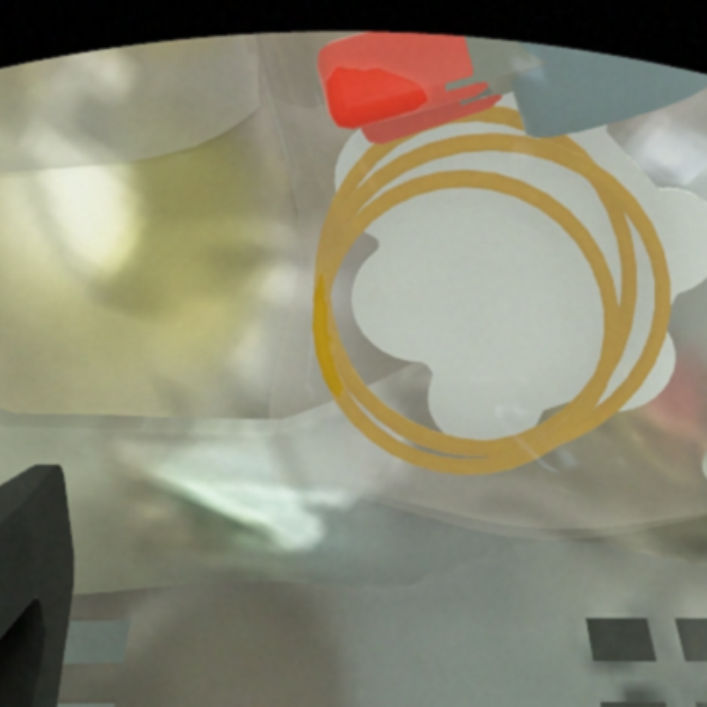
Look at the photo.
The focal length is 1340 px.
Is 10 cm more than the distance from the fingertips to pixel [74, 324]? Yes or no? Yes.
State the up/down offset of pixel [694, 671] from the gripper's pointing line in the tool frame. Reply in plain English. 5.0 cm down relative to the gripper axis.
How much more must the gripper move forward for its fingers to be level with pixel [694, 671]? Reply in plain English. Around 2.9 cm to go.
